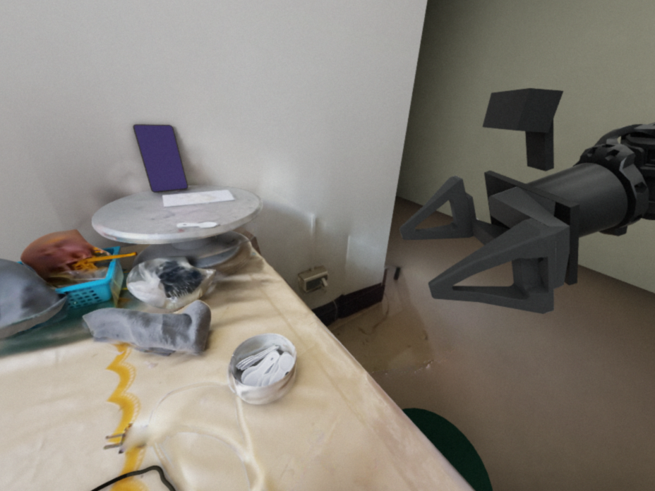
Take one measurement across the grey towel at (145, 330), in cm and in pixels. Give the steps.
True span ≈ 20.0 cm
Edges: (92, 335), (210, 324)
Span in pixels = √((210 - 92)² + (335 - 324)²) = 119 px
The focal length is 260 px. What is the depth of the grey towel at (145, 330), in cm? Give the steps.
Depth = focal length × true span / span in pixels = 260 × 20.0 / 119 = 43.7 cm
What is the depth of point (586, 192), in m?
0.188
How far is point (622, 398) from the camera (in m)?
1.258
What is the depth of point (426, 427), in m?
0.723
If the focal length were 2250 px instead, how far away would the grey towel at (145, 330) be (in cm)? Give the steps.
Depth = focal length × true span / span in pixels = 2250 × 20.0 / 119 = 378.2 cm
